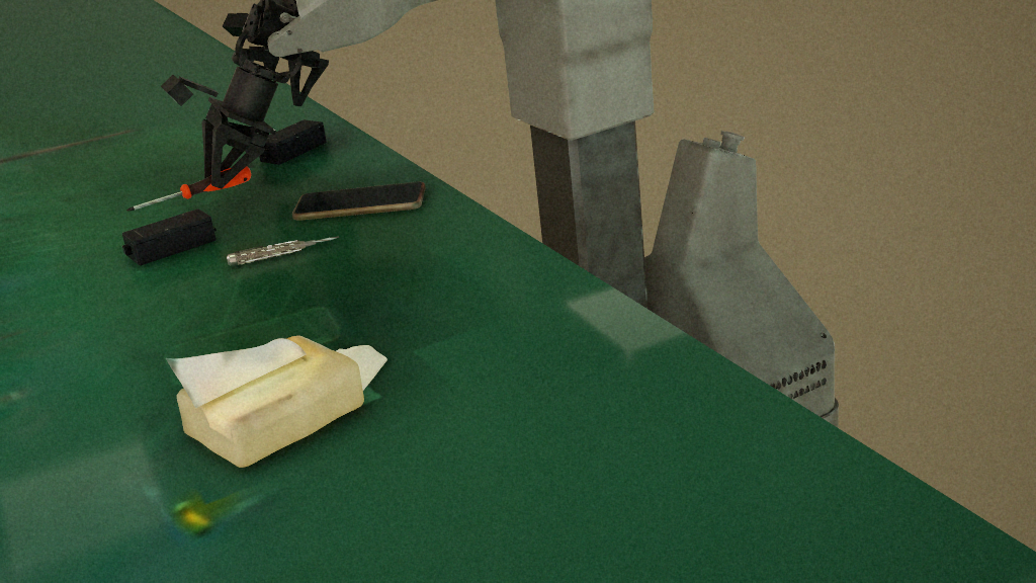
the small dark box located at column 290, row 146 distance to camera: 1.8 meters
the small screwdriver located at column 271, row 251 distance from lens: 1.5 meters
the dark box located at column 187, row 242 → the orange screwdriver located at column 198, row 187 length: 0.1 meters
the tissue box located at column 253, row 408 or the phone located at column 408, row 195 farther away: The phone
